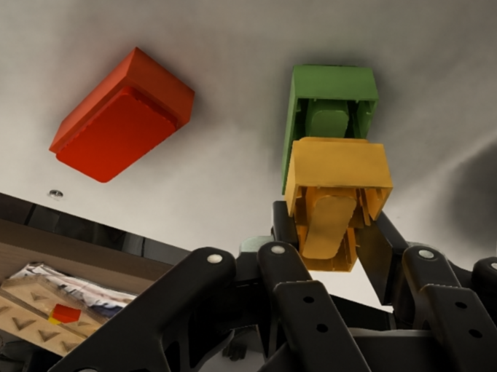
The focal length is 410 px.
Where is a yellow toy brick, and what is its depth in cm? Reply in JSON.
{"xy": [314, 194], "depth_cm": 14.5}
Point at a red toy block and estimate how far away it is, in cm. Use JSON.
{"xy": [90, 136], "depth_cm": 17.4}
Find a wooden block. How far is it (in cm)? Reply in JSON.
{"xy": [36, 295], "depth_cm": 55.4}
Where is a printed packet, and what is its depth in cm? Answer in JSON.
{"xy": [114, 298], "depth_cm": 56.7}
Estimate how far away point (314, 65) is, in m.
0.169
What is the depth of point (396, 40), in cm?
16.1
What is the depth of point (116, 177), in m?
0.235
